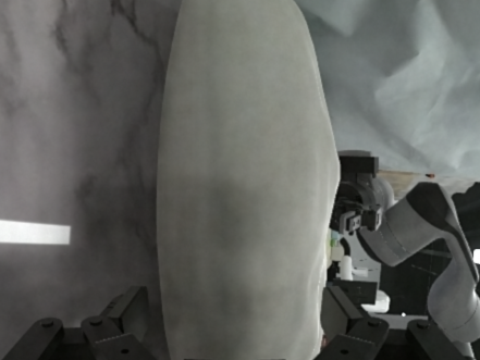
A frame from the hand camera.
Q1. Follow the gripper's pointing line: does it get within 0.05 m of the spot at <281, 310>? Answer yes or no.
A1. Yes

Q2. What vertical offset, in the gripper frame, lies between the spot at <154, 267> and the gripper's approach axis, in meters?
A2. Jog 0.002 m up.

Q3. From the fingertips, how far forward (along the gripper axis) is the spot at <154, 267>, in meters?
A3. About 0.046 m, forward only.

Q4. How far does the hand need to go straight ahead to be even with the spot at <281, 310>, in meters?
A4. It's 0.008 m.

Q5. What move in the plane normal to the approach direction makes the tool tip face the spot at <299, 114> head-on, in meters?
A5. Go 0.036 m right and 0.095 m up.

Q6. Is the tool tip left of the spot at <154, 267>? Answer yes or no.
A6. No

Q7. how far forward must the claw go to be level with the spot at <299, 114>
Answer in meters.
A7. 0.027 m forward.

